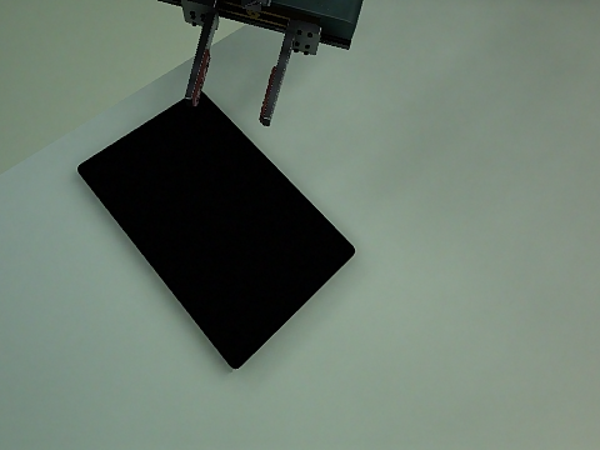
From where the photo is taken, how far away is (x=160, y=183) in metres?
0.51

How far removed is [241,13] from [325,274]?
20.4 centimetres

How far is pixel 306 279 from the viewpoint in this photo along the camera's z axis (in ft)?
1.60

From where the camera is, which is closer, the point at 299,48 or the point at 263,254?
the point at 263,254

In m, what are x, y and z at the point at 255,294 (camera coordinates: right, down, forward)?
(-0.030, 0.047, 0.474)

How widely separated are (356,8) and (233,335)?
0.25 metres

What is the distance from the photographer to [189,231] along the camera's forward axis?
493 millimetres

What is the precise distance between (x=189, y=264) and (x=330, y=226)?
0.359 ft

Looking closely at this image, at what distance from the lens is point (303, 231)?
51.1cm

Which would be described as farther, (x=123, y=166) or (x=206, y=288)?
(x=123, y=166)

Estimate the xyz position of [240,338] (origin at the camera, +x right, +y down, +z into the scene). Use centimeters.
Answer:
(-3.9, 7.3, 45.3)

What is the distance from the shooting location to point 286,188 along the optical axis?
1.744 feet

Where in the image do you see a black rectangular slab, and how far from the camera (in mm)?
[219,200], 513 mm

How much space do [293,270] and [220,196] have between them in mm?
80

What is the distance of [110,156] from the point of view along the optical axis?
519 millimetres

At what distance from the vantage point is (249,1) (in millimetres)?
481

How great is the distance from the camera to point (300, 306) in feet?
1.56

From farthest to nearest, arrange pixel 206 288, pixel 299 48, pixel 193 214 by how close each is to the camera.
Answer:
pixel 299 48
pixel 193 214
pixel 206 288
